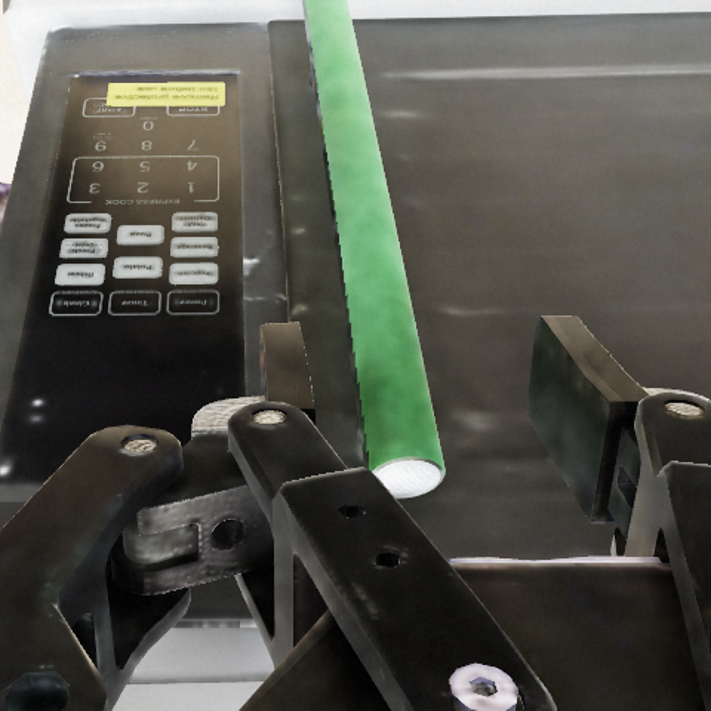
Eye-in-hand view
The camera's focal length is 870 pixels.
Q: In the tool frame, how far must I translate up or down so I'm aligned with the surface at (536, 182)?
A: up: 1.2 cm
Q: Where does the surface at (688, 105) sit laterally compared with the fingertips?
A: right: 11.5 cm
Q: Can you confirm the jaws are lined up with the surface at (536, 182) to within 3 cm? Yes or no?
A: no
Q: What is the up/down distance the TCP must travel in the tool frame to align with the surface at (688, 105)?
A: up: 2.9 cm
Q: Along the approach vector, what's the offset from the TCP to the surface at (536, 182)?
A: 10.7 cm
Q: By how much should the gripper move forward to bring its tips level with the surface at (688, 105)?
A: 14.6 cm
